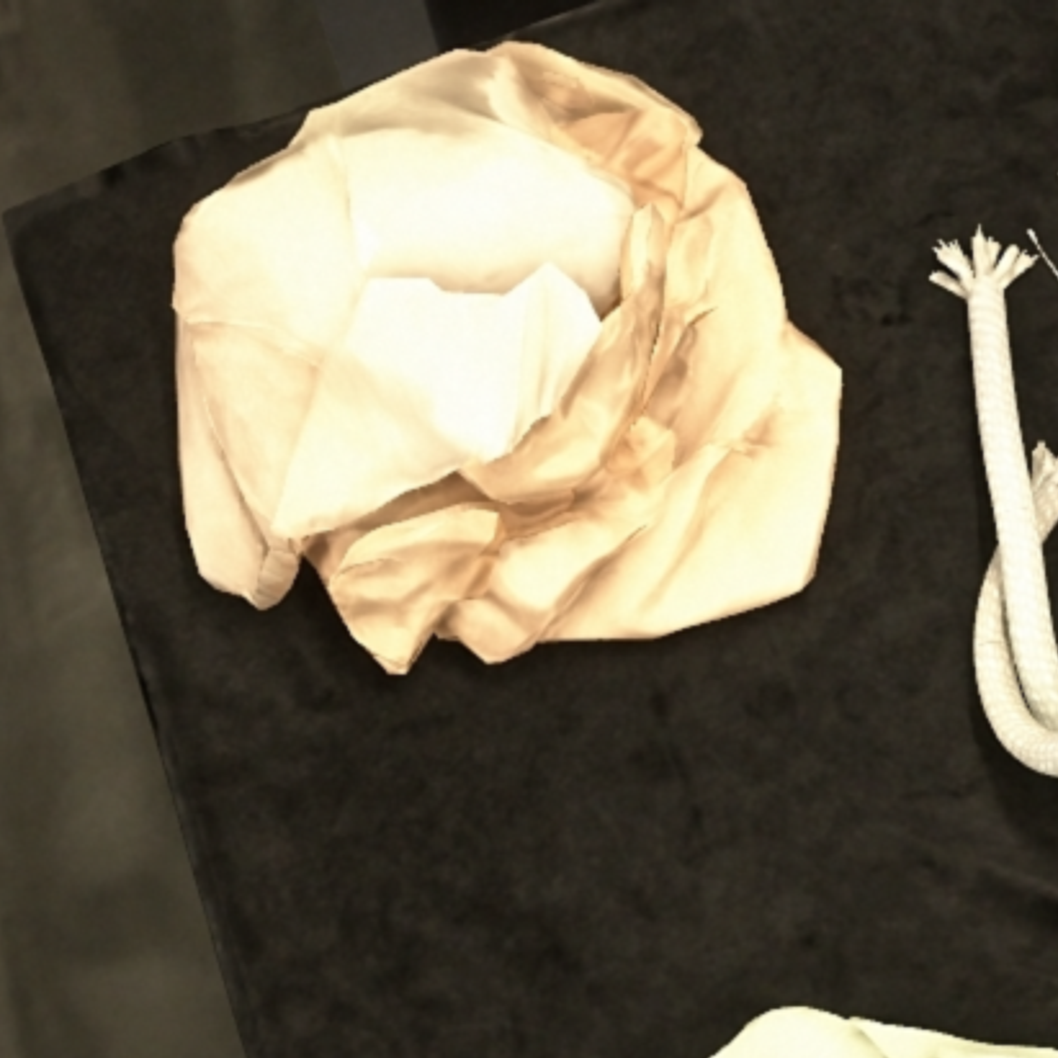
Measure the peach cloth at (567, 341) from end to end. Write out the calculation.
Actual span ≈ 19.4 cm
Edge pixels: (177, 401), (784, 308)
Span in the image = √((784 - 177)² + (401 - 308)²) = 614 px
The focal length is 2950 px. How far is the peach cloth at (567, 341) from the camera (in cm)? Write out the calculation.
Depth = focal length · actual span / span in the image = 2950 · 19.4 / 614 = 93.2 cm
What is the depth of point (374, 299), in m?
0.87
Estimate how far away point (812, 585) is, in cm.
92.9
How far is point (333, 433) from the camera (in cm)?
88.5
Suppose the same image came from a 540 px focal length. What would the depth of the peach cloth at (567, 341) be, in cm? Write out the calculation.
Depth = focal length · actual span / span in the image = 540 · 19.4 / 614 = 17.1 cm
